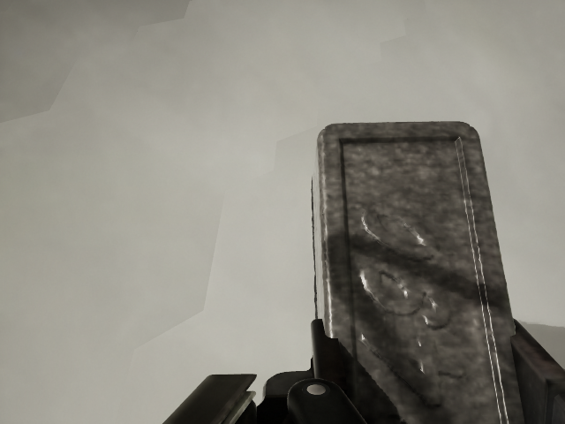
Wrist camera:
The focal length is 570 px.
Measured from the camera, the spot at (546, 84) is 19 in away.
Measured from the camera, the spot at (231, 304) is 10 in away.
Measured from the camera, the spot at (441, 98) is 17 in away.
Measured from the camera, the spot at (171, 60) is 14 in away.
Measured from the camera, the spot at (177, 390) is 9 in away.
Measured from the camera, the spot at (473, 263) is 6 in away.
